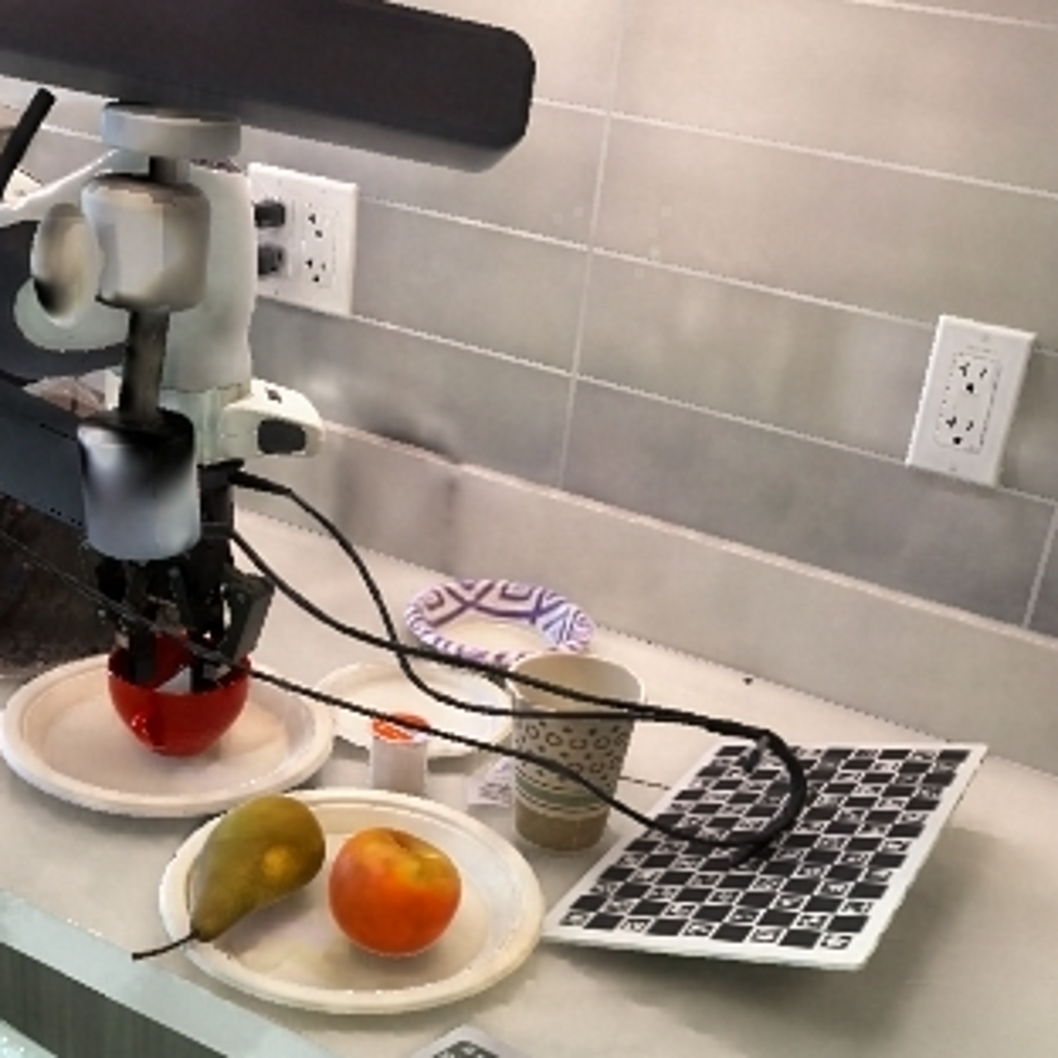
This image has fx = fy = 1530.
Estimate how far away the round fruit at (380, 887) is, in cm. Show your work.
Real size ≈ 7.3 cm
Edges: (332, 863), (450, 923)
Size in the image = √((450 - 332)² + (923 - 863)²) = 132 px
Depth = focal length · real size / size in the image = 1530 · 7.3 / 132 = 84.6 cm
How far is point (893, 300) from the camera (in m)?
1.116
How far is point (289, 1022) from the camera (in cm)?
81.2
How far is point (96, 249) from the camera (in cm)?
36.1
